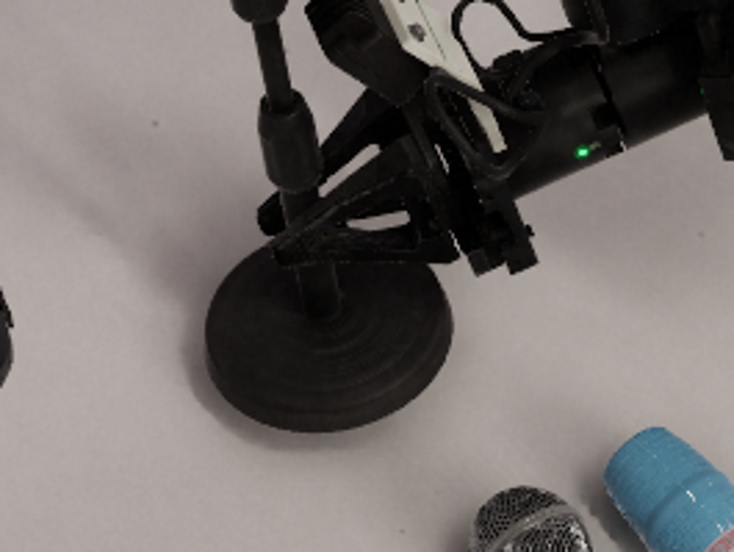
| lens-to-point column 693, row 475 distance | 140 centimeters. |
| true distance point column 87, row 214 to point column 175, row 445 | 14 centimeters. |
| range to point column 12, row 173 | 155 centimeters. |
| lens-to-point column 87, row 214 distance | 154 centimeters. |
